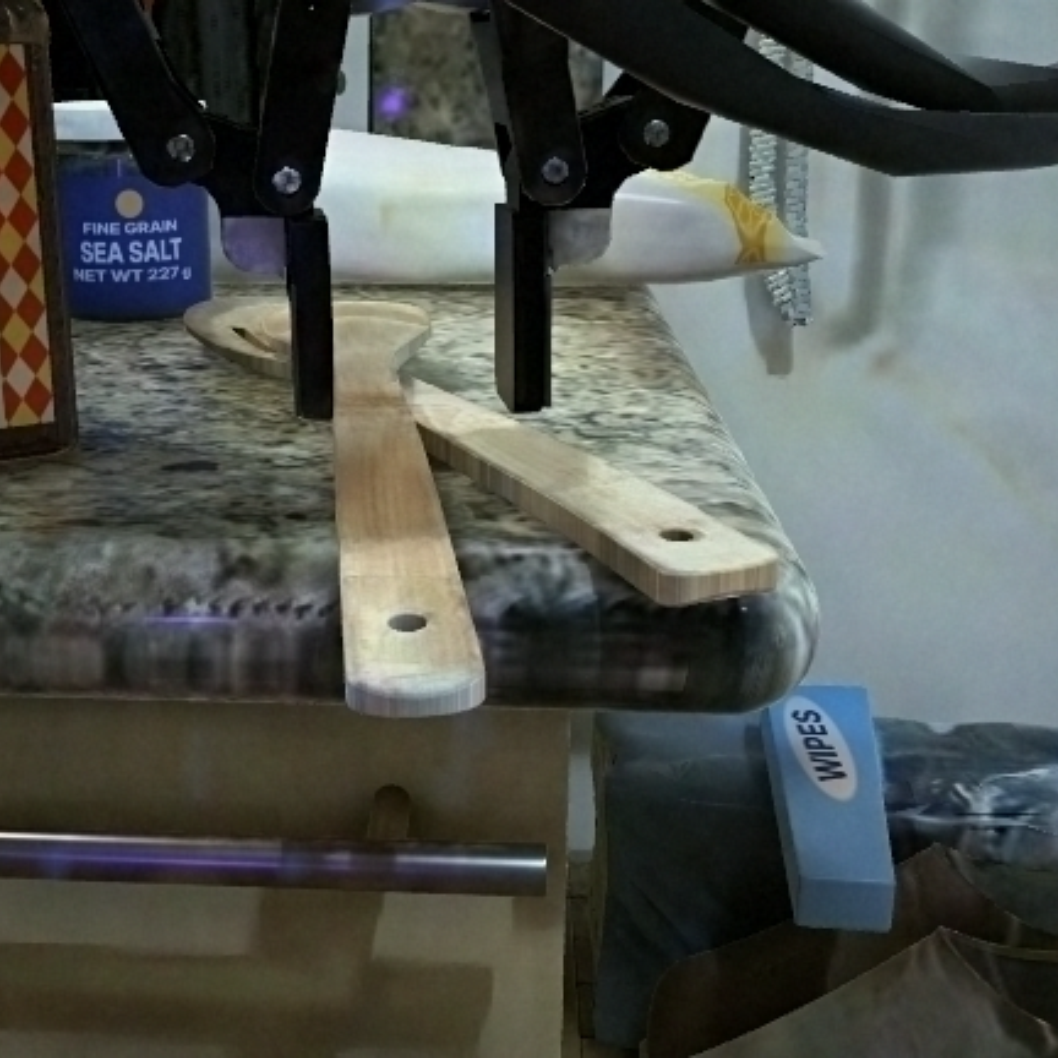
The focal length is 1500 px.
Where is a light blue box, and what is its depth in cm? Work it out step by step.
Pixel: (829, 819)
Endpoints: (776, 817), (883, 802)
Size in pixels = sqrt((883 - 776)**2 + (817 - 802)**2) = 108 px
Physical size ~ 4.6 cm
Depth = focal length * physical size / size in pixels = 1500 * 4.6 / 108 = 63.9 cm
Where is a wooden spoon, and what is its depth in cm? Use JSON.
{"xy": [412, 662], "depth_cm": 26.6}
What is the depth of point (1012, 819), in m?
0.72
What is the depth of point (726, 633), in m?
0.31
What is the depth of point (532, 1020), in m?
0.38
